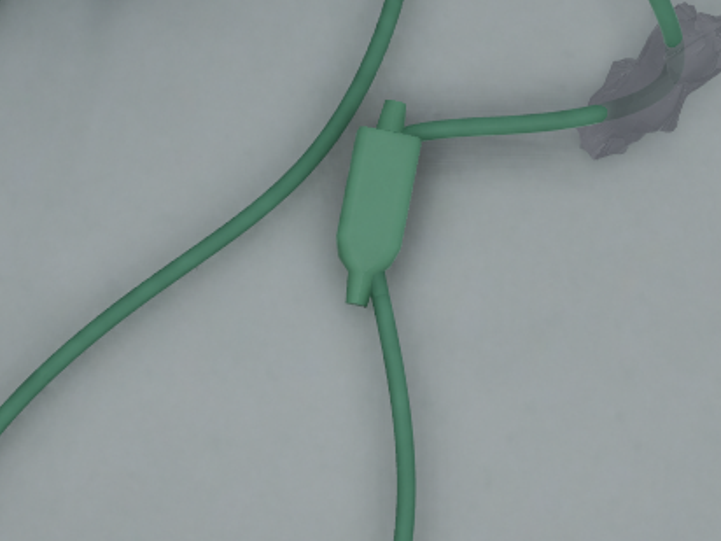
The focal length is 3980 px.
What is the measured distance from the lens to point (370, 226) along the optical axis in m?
0.76

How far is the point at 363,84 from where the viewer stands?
77.3 cm

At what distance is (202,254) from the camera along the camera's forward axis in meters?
0.76

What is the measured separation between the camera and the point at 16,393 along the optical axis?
2.443ft

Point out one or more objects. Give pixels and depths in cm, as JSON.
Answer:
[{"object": "green cable", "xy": [657, 72], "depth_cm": 74.1}]
